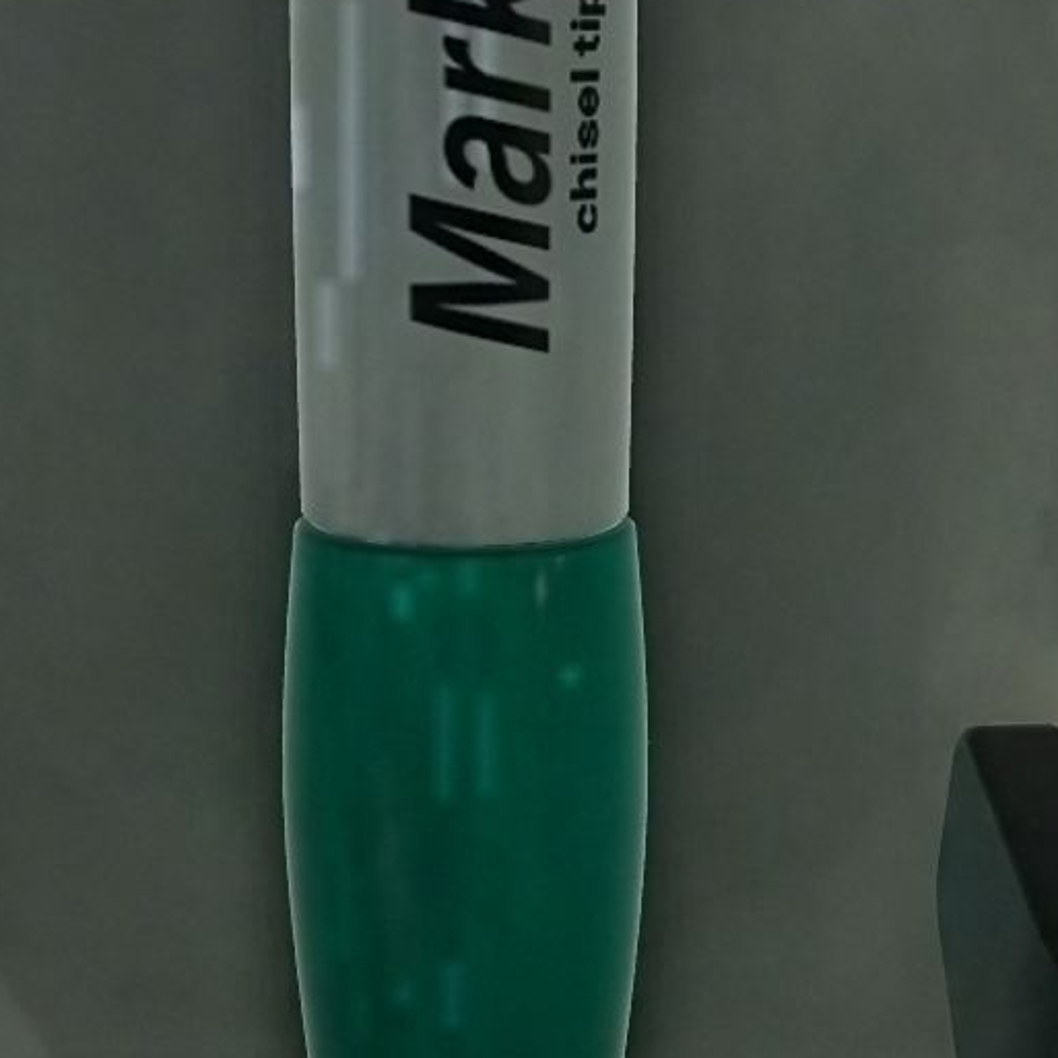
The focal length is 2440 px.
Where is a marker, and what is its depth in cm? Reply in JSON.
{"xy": [421, 122], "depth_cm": 13.6}
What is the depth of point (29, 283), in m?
0.172
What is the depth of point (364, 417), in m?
0.139
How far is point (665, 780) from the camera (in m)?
0.175
